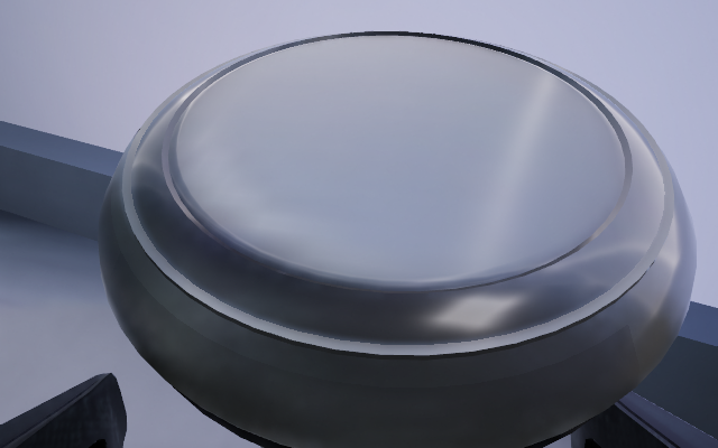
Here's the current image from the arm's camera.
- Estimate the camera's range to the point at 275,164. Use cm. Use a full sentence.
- The z-distance from the camera to the point at 275,164 is 4.5 cm.
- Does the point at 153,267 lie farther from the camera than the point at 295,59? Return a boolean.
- false
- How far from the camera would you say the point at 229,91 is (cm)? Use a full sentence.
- Seen from the camera, the point at 229,91 lies at a depth of 5.5 cm.
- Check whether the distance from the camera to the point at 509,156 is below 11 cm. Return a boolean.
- true
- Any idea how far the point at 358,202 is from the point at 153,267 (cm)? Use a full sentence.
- A straight line from the point at 358,202 to the point at 153,267 would be 1.7 cm long.
